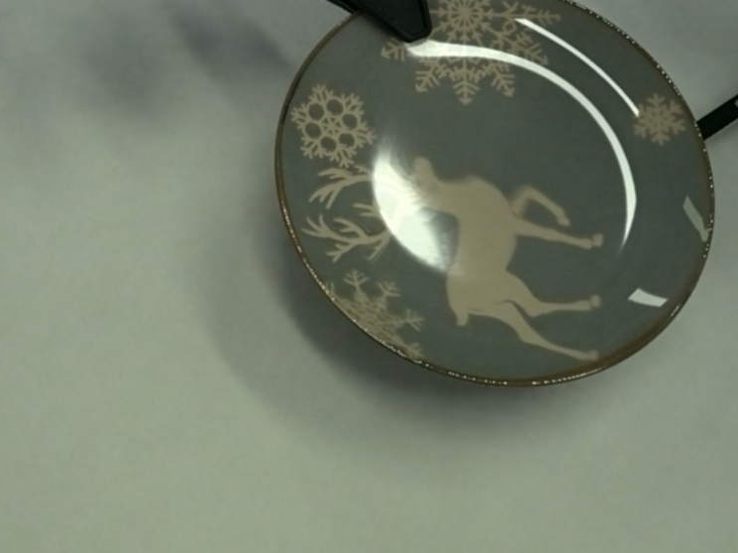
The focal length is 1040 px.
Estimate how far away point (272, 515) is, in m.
0.518
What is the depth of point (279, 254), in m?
0.592
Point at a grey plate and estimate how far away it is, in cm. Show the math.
Location: (453, 238)
Edges: (292, 81), (697, 284)
Span in pixels = sqrt((697 - 292)^2 + (284 - 81)^2) = 453 px
Actual span: about 21.7 cm
Depth = focal length * actual span / span in pixels = 1040 * 21.7 / 453 = 49.8 cm
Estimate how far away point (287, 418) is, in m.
0.543
